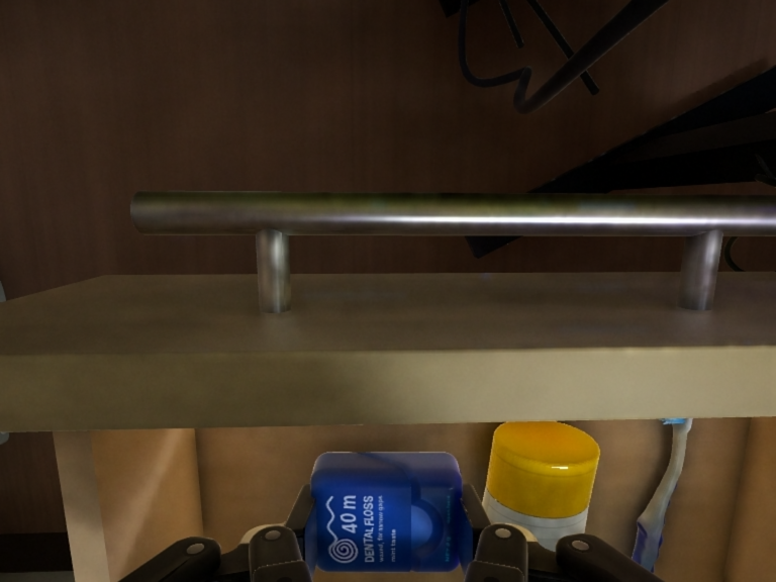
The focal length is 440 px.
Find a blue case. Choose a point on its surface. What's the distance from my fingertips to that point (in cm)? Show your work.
Where the fingertips would meet: pixel (387, 506), depth ≈ 16.4 cm
Blue case: pixel (401, 502), depth ≈ 14.5 cm
Forward = object depth - fingertip depth = 14.5 - 16.4 = -1.9 cm
Right of the fingertips ≈ 0.5 cm
Down from the fingertips ≈ -1.0 cm
Total distance = √(forward² + right² + down²) = √((-1.9)² + 0.5² + (-1.0)²) = 2.2 cm
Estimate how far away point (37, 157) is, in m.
0.81
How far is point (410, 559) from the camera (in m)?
0.15
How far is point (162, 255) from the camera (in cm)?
85.4
